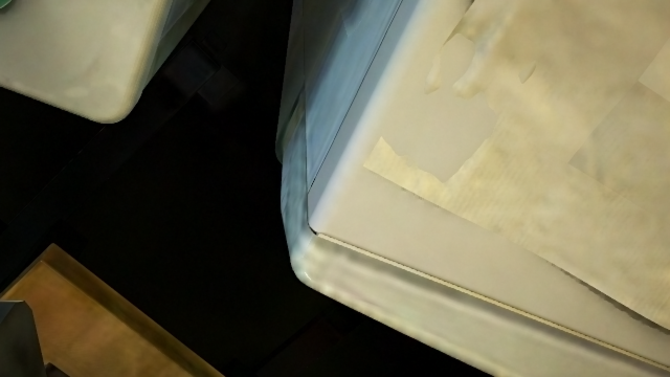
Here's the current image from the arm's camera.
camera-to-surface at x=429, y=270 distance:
281 mm
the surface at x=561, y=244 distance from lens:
276 mm
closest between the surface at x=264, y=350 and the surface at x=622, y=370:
the surface at x=622, y=370
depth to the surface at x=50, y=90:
326 mm
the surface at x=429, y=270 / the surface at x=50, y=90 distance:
197 mm
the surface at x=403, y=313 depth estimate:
290 mm
